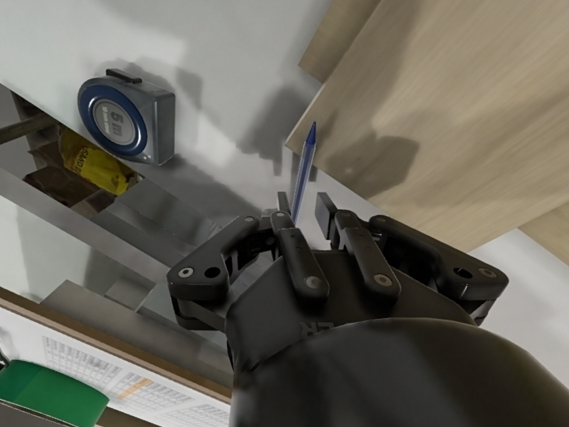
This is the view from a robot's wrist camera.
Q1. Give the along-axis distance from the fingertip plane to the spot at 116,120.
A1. 2.4 cm

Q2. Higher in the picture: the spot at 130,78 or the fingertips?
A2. the spot at 130,78

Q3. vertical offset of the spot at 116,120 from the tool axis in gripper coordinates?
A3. up: 6.1 cm

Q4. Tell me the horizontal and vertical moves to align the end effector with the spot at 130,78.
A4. left: 12.8 cm / up: 9.0 cm

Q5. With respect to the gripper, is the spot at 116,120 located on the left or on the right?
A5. left

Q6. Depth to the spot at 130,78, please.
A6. 15.7 cm

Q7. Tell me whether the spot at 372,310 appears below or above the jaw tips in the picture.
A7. below

